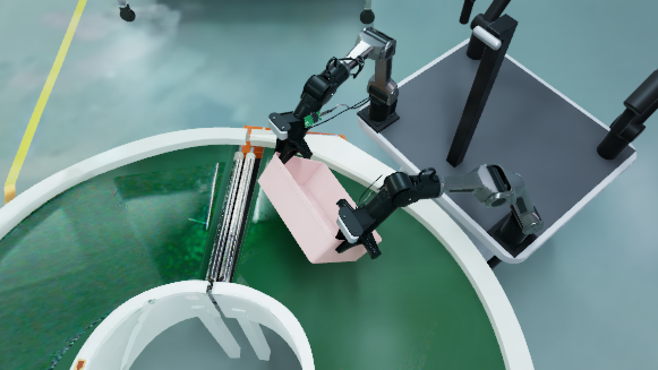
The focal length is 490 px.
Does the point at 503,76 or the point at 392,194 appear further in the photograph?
the point at 503,76

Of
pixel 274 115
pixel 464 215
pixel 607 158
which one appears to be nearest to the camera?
pixel 274 115

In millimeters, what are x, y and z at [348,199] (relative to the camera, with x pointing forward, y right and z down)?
(1425, 56, 43)

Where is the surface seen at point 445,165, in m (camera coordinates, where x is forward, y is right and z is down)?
(1.652, 0.390, -0.064)

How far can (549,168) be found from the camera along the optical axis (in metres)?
1.645

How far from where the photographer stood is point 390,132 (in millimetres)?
1726

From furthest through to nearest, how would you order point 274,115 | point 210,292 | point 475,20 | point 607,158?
point 475,20 → point 607,158 → point 210,292 → point 274,115

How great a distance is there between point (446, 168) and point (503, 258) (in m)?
0.345

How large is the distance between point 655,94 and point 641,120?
0.255 meters

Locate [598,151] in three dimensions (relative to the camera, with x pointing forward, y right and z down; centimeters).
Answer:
(166.7, 90.8, -11.4)

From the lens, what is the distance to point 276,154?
1.316 metres

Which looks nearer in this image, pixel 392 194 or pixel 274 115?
pixel 392 194

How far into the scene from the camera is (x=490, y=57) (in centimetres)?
124.2

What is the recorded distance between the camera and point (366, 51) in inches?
51.68

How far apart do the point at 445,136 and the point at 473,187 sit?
61.2cm

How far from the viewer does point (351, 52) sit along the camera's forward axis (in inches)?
51.37

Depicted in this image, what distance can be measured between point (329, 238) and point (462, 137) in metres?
0.600

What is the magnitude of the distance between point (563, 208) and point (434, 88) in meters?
0.618

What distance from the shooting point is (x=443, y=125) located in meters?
1.743

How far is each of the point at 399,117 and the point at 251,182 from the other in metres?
0.565

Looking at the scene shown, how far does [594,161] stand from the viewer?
1.658 meters

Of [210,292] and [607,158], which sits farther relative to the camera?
[607,158]

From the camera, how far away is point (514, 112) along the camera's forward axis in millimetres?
1770
